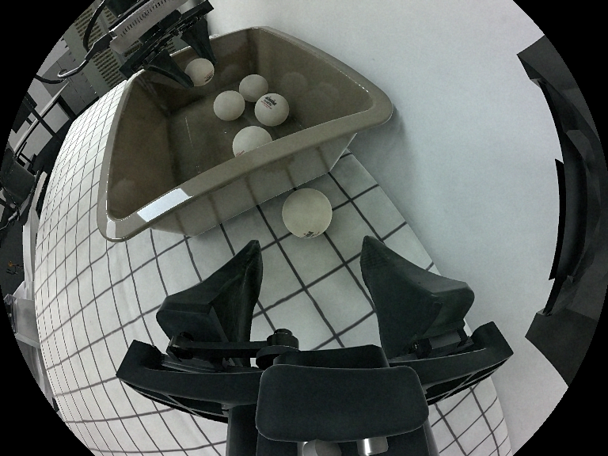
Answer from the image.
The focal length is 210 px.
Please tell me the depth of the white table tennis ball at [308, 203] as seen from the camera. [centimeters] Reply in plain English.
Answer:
Its depth is about 15.2cm.
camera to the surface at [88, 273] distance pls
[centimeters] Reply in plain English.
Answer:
Maybe 16.8cm.
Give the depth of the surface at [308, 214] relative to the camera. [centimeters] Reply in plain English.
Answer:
I'd say 15.2cm.
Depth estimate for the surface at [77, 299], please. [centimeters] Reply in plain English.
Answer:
The camera is 15.3cm from the surface at [77, 299].
